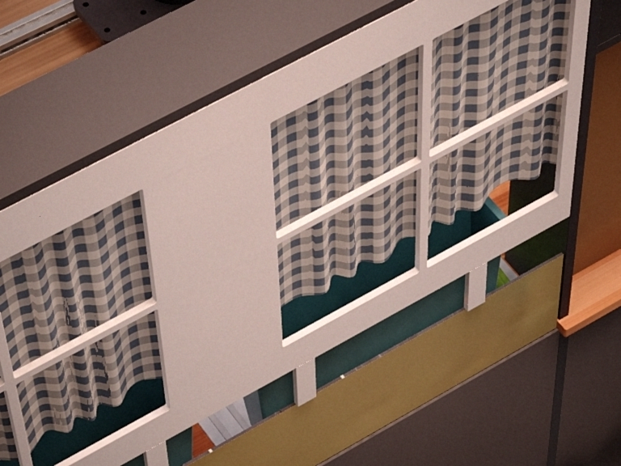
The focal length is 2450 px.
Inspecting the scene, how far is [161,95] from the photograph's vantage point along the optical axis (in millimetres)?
1646

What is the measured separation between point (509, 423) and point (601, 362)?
105mm

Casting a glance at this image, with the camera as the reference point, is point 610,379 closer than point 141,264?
No

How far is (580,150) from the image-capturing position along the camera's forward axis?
1984 millimetres

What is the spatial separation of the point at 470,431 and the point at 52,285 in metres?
0.605

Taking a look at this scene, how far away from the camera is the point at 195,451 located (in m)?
2.094

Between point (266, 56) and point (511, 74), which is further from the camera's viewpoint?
point (511, 74)

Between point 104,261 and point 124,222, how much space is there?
0.033 m

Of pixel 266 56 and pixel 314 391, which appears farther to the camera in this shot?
pixel 314 391

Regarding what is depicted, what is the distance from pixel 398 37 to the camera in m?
1.728

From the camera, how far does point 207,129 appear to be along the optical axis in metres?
1.673

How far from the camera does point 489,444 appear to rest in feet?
7.392

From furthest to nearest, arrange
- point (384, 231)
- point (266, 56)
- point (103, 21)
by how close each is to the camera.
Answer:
point (103, 21)
point (384, 231)
point (266, 56)

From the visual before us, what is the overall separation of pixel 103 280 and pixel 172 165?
11.5 centimetres

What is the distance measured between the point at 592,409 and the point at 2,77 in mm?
647

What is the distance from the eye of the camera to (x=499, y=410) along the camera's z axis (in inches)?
87.29

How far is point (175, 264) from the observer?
1.762 meters

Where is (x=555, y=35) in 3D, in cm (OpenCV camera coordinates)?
(18.7, -15.1, 187.5)

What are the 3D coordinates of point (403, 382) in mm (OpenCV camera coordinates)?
(79, 127, 2084)

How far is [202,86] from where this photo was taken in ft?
5.414

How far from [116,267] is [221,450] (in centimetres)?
28.8

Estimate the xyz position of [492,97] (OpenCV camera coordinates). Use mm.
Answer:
(139, -103, 1875)

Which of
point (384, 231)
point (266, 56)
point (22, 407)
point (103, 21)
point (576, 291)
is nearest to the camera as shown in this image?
point (266, 56)
